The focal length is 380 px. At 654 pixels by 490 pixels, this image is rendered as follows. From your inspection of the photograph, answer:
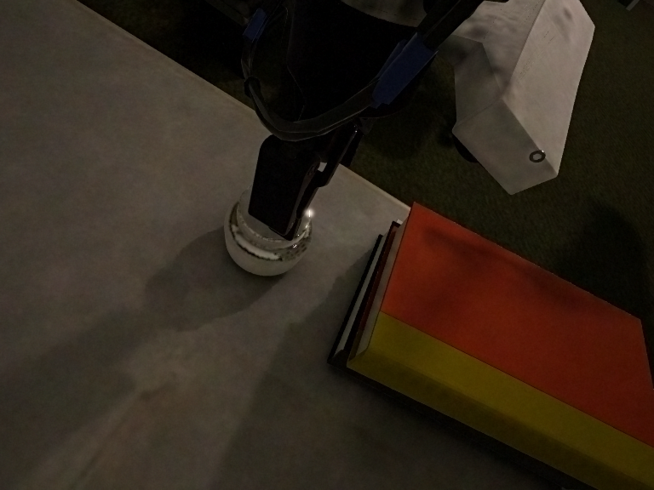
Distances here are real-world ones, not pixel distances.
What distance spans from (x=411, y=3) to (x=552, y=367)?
0.915ft

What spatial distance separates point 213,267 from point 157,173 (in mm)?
117

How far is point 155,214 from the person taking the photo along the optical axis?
14.20 inches

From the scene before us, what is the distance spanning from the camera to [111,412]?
274 millimetres

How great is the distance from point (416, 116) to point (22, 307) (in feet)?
4.139

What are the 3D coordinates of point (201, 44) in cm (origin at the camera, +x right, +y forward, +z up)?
(-37.8, 115.5, 60.4)

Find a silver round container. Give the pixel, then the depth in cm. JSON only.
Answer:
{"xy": [276, 265], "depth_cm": 33.4}

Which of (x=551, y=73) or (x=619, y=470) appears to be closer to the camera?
(x=551, y=73)

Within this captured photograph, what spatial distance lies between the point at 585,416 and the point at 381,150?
991 mm

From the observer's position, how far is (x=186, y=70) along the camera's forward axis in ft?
1.536

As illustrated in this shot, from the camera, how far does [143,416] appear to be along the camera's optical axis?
279 millimetres

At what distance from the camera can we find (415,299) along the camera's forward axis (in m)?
0.289

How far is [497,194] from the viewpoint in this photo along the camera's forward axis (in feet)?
4.077

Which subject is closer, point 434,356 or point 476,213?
point 434,356

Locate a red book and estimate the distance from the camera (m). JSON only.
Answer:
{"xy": [557, 408], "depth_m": 0.277}

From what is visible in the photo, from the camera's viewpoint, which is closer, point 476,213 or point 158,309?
point 158,309

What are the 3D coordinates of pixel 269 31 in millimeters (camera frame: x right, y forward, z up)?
(-169, 1125, 626)

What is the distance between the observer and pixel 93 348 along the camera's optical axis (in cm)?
29.1

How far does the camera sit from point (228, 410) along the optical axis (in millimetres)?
297
